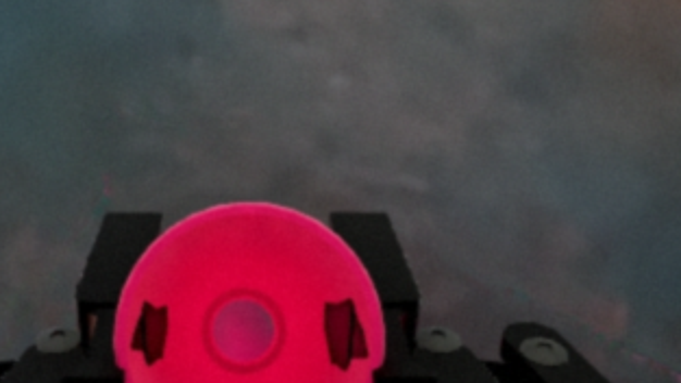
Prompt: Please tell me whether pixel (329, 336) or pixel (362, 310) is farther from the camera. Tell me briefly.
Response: Seen from the camera, of pixel (329, 336) and pixel (362, 310) the further one is pixel (329, 336).

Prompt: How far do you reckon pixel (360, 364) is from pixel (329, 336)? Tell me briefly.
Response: The distance separating pixel (360, 364) and pixel (329, 336) is roughly 0.023 metres.

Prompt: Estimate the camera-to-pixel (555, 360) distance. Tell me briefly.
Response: The depth of pixel (555, 360) is 0.083 metres.

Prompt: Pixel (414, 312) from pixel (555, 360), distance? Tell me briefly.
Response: Going straight from pixel (414, 312) to pixel (555, 360) covers 0.015 metres.

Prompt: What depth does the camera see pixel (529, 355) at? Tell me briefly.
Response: The estimated depth of pixel (529, 355) from the camera is 0.084 metres.

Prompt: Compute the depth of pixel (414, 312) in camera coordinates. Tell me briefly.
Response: Pixel (414, 312) has a depth from the camera of 0.089 metres.

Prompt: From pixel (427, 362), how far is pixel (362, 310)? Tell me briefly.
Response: As the crow flies, pixel (427, 362) to pixel (362, 310) is 0.008 metres.

